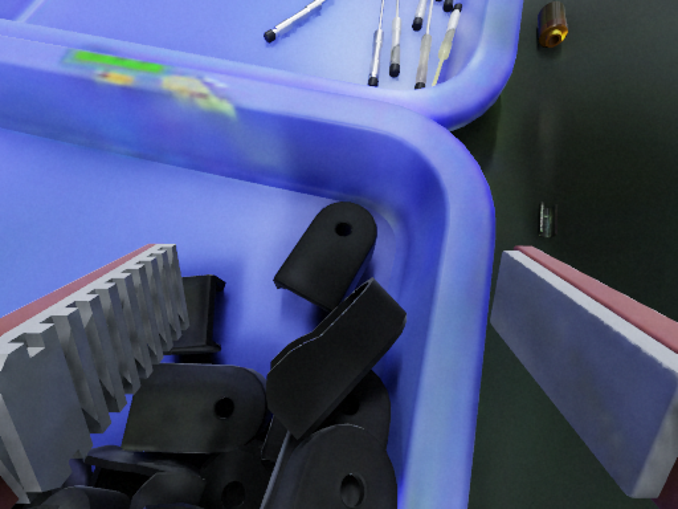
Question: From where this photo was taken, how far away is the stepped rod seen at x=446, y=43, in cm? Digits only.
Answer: 18.4

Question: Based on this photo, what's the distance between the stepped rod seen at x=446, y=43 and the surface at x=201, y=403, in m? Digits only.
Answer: 0.210

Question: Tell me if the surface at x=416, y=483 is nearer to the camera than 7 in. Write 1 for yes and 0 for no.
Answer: 1

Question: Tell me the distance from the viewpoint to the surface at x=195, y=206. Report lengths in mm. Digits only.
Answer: 158

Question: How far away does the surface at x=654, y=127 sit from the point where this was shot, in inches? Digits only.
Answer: 6.5

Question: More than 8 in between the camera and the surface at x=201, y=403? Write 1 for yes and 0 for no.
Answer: 0

